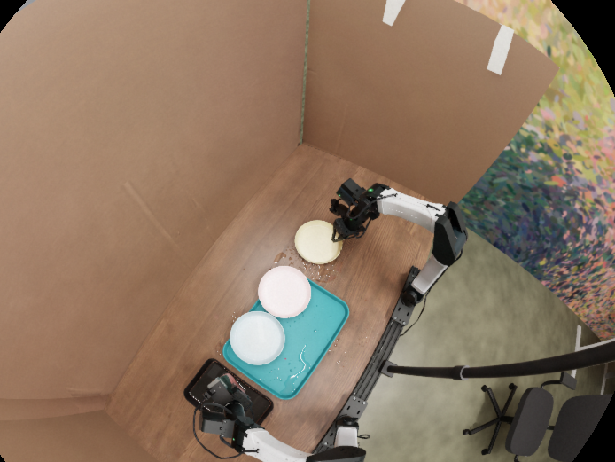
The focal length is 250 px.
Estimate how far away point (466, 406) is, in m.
1.21
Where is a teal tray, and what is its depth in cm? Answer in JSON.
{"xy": [315, 333], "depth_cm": 81.0}
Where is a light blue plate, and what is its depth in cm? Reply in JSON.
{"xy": [268, 339], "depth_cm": 79.2}
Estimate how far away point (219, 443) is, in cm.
63.4
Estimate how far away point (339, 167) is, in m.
1.13
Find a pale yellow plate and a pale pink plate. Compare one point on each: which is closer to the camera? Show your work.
Pale yellow plate: pixel (314, 238), depth ≈ 95.8 cm
Pale pink plate: pixel (281, 296), depth ≈ 85.0 cm
Depths: 85.0 < 95.8
Closer to the camera: pale pink plate
